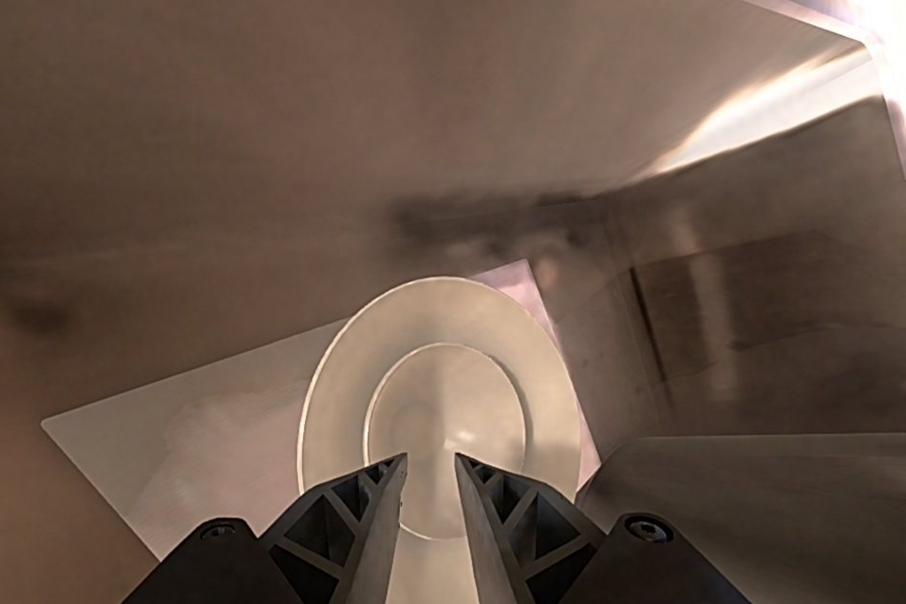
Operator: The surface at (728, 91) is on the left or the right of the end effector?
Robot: right
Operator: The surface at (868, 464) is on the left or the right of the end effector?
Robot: right
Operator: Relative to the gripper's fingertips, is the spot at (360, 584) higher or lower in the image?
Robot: lower
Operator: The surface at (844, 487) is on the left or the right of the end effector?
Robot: right
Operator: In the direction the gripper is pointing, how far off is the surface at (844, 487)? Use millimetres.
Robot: 86mm
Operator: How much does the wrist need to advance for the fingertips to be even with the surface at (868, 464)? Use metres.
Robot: 0.092m
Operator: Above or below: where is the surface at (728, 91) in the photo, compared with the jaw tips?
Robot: above
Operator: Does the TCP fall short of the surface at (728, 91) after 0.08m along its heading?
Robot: yes
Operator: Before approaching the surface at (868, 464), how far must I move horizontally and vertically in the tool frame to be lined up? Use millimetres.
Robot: 242mm to the right / 45mm down
